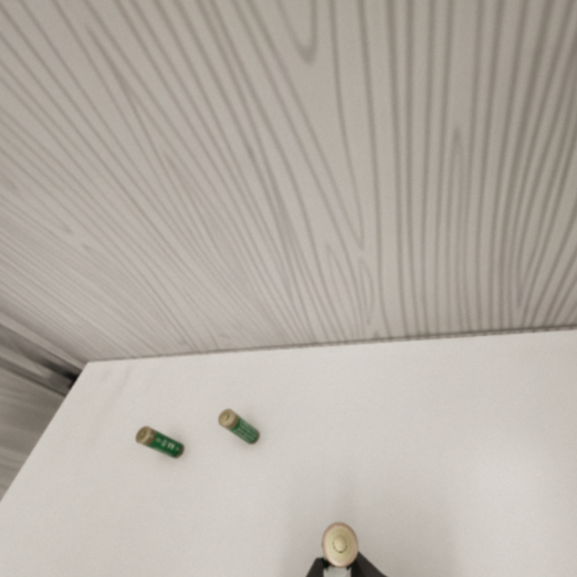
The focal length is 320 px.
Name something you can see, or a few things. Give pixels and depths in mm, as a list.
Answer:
- green battery (335,542): 114 mm

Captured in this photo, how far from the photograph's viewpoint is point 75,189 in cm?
23.9

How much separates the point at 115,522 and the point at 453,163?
383 mm

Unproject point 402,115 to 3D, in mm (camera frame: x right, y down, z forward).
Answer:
(61, -89, 164)

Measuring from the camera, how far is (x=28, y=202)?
0.256 metres

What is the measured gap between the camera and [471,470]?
0.204 metres

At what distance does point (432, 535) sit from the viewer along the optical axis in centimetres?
19.0

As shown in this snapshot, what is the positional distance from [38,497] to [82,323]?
0.583ft

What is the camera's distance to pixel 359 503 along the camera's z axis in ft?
0.712

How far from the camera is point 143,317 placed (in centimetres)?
35.0

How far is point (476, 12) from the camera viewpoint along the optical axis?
0.131 meters

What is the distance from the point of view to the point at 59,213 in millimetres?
260

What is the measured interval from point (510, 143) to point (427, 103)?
5.1 cm

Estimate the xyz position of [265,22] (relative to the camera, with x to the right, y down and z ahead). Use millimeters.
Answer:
(-9, -118, 148)

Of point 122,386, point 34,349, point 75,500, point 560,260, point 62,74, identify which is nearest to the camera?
point 62,74

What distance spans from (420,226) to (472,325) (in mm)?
118

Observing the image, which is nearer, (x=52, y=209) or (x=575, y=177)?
(x=575, y=177)

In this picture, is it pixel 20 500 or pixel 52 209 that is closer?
pixel 52 209
